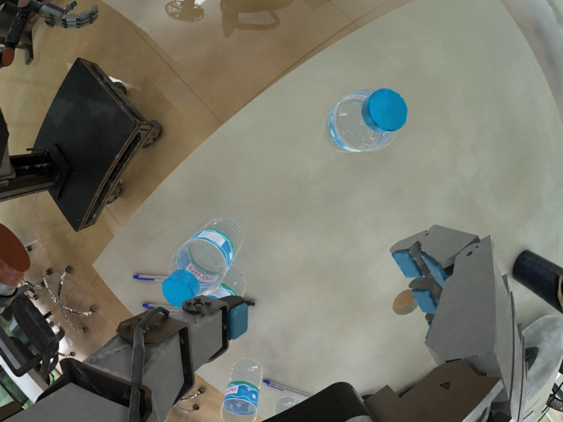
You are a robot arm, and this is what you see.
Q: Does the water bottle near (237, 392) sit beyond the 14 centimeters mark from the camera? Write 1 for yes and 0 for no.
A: 1
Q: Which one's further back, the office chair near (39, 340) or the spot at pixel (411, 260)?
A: office chair near (39, 340)
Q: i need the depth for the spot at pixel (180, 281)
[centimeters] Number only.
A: 18
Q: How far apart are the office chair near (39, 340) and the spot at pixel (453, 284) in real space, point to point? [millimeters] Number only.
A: 1878
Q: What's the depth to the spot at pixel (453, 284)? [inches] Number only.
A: 3
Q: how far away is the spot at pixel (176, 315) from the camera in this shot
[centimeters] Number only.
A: 11
